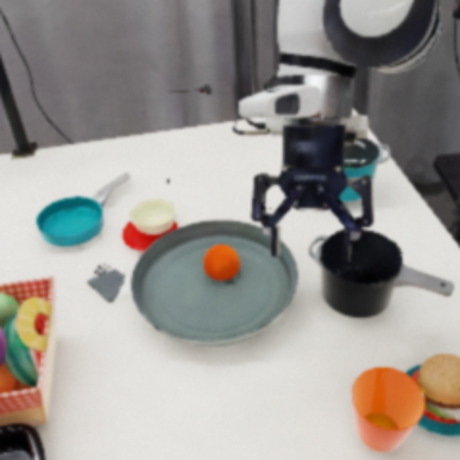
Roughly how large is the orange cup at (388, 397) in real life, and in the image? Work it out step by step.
Actual size ≈ 9.2 cm
Edge pixels: (388, 368), (388, 452)
Size in the image = 452 - 368 = 84 px
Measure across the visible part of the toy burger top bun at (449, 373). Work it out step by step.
Actual size ≈ 5.9 cm
Edge pixels: (449, 354), (449, 403)
Size in the image = 403 - 354 = 49 px
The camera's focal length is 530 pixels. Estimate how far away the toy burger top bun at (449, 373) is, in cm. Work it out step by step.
Depth = focal length · actual size / size in the image = 530 · 5.9 / 49 = 63.8 cm
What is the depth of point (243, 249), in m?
0.878
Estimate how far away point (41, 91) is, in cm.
161.0
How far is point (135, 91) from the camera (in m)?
1.690
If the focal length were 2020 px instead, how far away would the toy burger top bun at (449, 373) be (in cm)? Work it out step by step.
Depth = focal length · actual size / size in the image = 2020 · 5.9 / 49 = 243.2 cm
